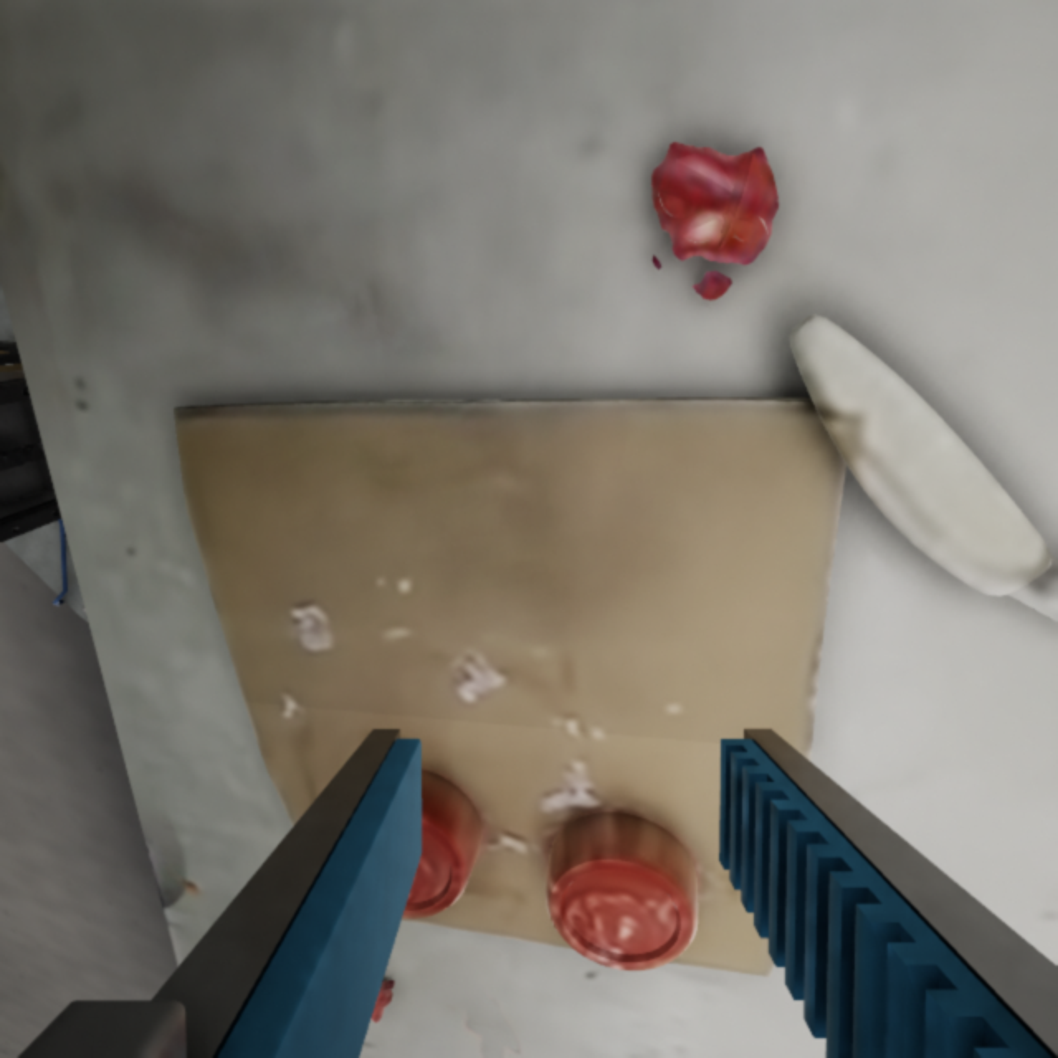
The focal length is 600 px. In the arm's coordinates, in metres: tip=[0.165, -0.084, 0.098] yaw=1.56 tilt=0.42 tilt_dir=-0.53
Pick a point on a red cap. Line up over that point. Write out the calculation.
Red cap: at (602, 901)
Going straight down, the gripper lands at: (613, 581)
Gap right in the picture: about 0.003 m
Gap up in the picture: about -0.086 m
Picture right, in the arm's axes = (cos(yaw), sin(yaw)) = (cos(1.56), sin(1.56)) = (0.011, 1.000)
Picture up, in the arm's axes = (-sin(yaw), cos(yaw)) = (-1.000, 0.011)
Move = gap right * picture right + gap up * picture up = 0.003 * (0.011, 1.000) + (-0.086) * (-1.000, 0.011) = (0.086, 0.002) m
New position = tip + move = (0.165, -0.084) + (0.086, 0.002) = (0.251, -0.082) m
Distance to move = sqrt(0.086^2 + 0.002^2) = 0.086 m
Lined up before moving (within 0.02 m)? 0.086 >= 0.02, so no
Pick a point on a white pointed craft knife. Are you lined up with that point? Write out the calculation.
White pointed craft knife: at (865, 404)
Going straight down, the gripper lands at: (613, 581)
Gap right in the picture: about 0.041 m
Gap up in the picture: about 0.042 m
Picture right, in the arm's axes = (cos(yaw), sin(yaw)) = (cos(1.56), sin(1.56)) = (0.011, 1.000)
Picture up, in the arm's axes = (-sin(yaw), cos(yaw)) = (-1.000, 0.011)
Move = gap right * picture right + gap up * picture up = 0.041 * (0.011, 1.000) + 0.042 * (-1.000, 0.011) = (-0.042, 0.041) m
New position = tip + move = (0.165, -0.084) + (-0.042, 0.041) = (0.123, -0.043) m
Distance to move = sqrt((-0.042)^2 + 0.041^2) = 0.059 m
Lined up (within 0.02 m)? 0.059 >= 0.02, so no
